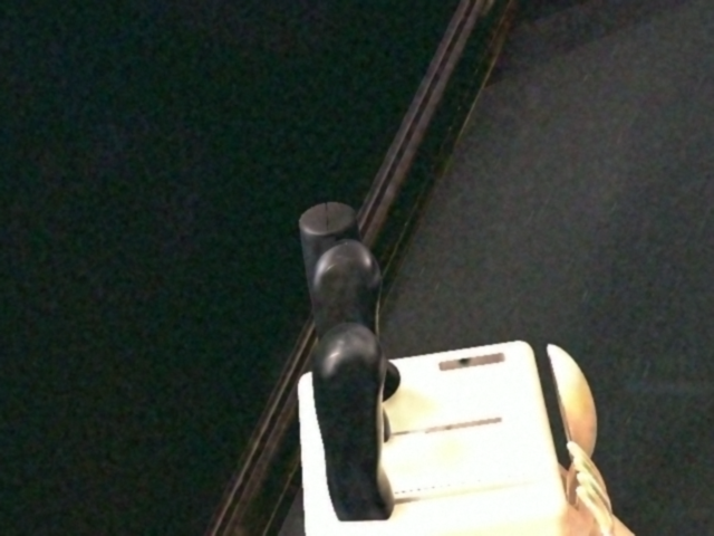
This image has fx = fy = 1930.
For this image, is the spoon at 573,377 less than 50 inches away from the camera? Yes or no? yes
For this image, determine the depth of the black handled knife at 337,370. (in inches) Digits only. 17.6
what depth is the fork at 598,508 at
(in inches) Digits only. 18.9
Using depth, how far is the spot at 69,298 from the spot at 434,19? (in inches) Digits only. 10.3
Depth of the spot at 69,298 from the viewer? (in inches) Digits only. 28.8
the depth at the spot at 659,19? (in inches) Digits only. 31.8
